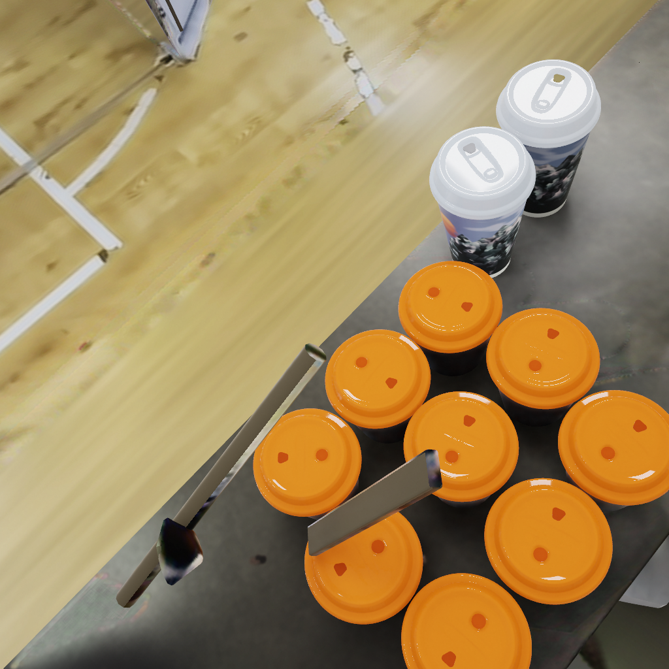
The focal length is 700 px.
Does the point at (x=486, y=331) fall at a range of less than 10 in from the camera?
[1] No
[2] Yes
1
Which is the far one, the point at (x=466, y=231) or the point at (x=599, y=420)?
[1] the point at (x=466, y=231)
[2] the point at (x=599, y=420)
1
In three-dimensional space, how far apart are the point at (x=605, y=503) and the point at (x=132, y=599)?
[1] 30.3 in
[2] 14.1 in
2
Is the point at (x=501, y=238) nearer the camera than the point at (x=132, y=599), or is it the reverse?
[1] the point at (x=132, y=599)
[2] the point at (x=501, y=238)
1
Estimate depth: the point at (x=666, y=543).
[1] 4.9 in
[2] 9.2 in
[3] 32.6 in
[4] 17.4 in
3
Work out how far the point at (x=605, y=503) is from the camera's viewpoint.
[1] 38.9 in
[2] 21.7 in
2
